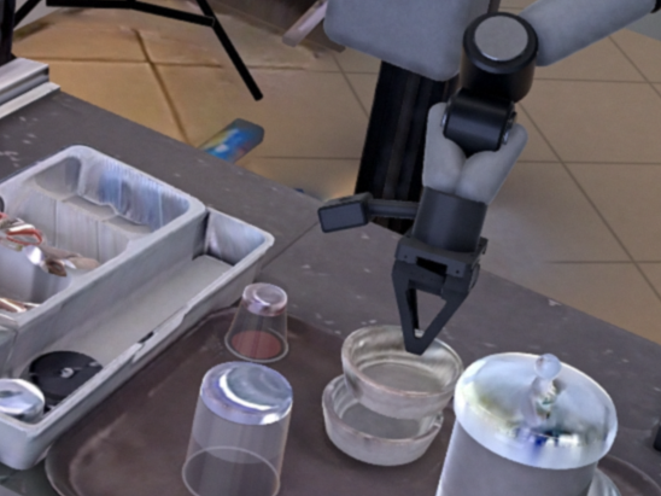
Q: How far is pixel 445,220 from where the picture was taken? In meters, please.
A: 1.49 metres
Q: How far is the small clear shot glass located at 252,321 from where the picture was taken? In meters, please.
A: 1.60 metres
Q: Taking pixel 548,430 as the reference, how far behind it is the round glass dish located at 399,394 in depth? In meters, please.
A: 0.24 metres
